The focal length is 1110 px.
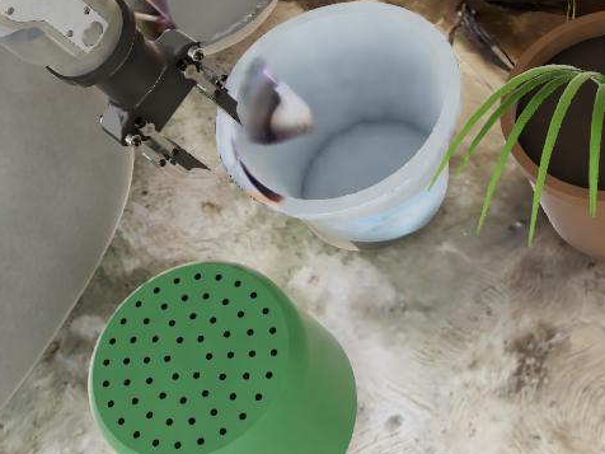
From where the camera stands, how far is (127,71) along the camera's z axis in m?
0.751

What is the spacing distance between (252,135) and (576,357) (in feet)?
1.170

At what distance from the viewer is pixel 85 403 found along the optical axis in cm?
107.9

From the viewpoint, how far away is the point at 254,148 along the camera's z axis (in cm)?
104.6

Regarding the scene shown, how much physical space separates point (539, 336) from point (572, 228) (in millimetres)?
100

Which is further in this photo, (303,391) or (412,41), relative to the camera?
(412,41)

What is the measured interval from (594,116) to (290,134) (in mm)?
399

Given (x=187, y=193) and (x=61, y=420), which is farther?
(x=187, y=193)

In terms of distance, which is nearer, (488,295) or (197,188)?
(488,295)

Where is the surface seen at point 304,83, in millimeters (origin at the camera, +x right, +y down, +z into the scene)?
(2, -140, 1084)

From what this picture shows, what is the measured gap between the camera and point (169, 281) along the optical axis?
92.1 cm

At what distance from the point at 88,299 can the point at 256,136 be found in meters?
0.254

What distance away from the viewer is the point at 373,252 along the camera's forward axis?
42.00 inches

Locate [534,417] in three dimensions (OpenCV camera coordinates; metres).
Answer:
(0.196, 0.161, 0.942)

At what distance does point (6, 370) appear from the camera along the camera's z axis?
1004 mm

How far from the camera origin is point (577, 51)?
37.59 inches

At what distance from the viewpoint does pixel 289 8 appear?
125.4cm
